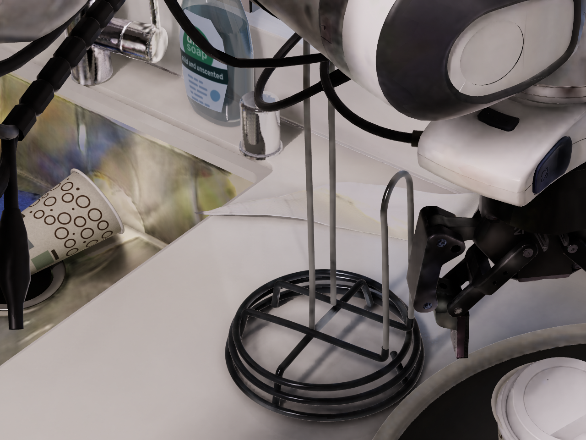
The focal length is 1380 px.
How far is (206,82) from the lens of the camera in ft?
4.743

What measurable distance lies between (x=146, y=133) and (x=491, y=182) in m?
0.860

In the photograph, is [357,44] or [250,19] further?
[250,19]

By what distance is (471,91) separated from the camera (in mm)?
618

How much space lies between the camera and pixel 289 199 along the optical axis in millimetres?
1359

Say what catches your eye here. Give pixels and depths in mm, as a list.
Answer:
- tap lever (148, 36): 1469 mm
- paper cup (74, 215): 1567 mm
- wire holder (260, 293): 1204 mm

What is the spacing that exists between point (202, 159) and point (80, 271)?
0.237 metres

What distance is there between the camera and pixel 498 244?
2.557ft

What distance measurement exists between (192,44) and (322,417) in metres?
0.484

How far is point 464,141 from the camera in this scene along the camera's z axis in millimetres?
684

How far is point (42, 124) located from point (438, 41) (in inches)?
44.60

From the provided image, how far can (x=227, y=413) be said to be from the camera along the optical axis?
1.130 m

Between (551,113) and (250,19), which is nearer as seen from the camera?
(551,113)

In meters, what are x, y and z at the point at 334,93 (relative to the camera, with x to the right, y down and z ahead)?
(0.023, -0.072, 0.781)

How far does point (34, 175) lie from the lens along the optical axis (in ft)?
5.694

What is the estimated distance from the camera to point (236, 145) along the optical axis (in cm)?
144.3

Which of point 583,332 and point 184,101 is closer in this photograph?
point 583,332

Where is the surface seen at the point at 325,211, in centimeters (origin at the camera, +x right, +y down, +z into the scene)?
(3.1, -0.9, 133.9)
